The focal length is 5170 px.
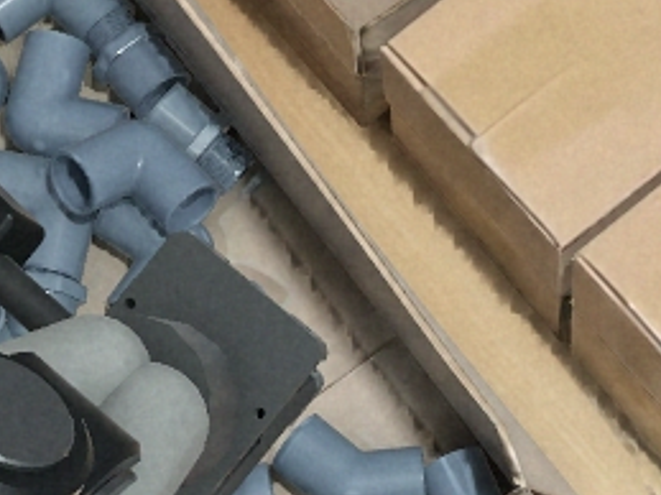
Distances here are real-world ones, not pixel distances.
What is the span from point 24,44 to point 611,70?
238 mm

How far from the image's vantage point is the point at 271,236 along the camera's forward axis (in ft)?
6.418

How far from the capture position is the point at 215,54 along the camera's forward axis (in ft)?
6.206

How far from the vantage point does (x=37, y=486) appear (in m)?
1.521

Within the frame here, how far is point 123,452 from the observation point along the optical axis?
1.593 meters

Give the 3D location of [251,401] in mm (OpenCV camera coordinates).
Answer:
(-26, 51, 1697)

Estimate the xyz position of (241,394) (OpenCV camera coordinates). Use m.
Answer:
(-0.029, 0.048, 1.698)

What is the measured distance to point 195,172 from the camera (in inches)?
75.51

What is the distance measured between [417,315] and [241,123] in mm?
145

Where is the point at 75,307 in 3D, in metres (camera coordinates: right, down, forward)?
(-0.096, 0.022, 1.934)

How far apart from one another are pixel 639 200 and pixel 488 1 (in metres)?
0.092

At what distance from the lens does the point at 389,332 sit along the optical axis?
76.37 inches

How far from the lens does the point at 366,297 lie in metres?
1.945

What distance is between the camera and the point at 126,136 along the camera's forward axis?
192.1 centimetres

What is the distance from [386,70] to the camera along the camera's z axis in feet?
6.196
